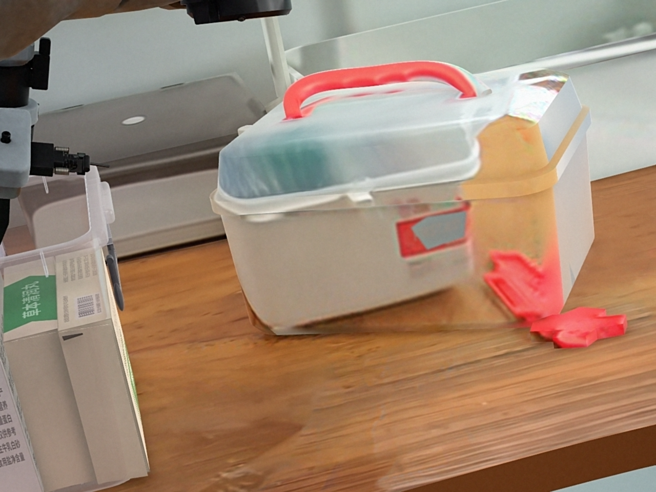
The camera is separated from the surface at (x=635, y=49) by 1.152 m.
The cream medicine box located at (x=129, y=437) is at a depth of 0.812 m.
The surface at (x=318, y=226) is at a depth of 0.951 m.
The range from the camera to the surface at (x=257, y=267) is 0.980 m.
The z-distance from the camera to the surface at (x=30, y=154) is 0.809 m.
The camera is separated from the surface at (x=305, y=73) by 1.369 m.
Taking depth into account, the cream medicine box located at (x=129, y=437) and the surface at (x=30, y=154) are 0.174 m apart.
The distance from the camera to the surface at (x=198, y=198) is 1.233 m.
